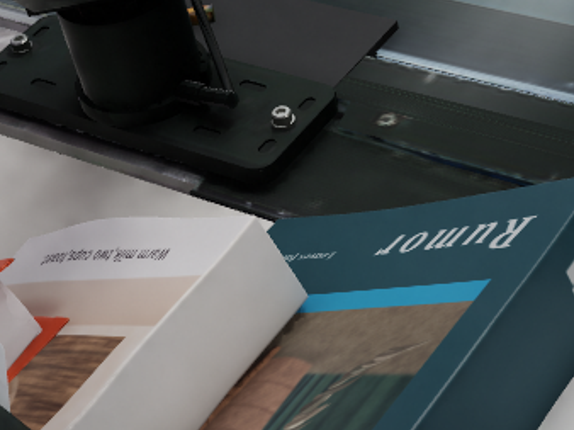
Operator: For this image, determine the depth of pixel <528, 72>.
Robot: 701 mm
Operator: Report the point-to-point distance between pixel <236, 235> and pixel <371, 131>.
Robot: 200 mm
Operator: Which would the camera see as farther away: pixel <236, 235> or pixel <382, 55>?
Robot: Pixel <382, 55>
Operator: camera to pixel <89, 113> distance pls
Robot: 716 mm
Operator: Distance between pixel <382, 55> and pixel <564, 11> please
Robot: 99 mm
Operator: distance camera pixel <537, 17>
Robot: 735 mm
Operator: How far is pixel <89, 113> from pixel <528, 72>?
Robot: 223 mm
